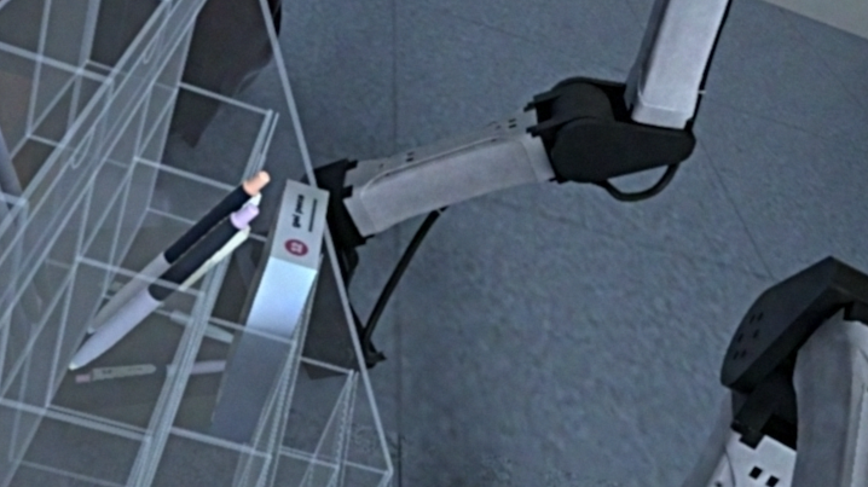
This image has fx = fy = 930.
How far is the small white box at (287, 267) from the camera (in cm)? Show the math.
Real size ≈ 9.4 cm
Edges: (265, 332), (315, 187)
Size in pixels = √((315 - 265)² + (332 - 187)²) = 153 px
Depth = focal length · real size / size in pixels = 930 · 9.4 / 153 = 57.1 cm
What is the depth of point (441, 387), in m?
0.97
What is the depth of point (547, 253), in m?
1.24
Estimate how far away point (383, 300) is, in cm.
87.0
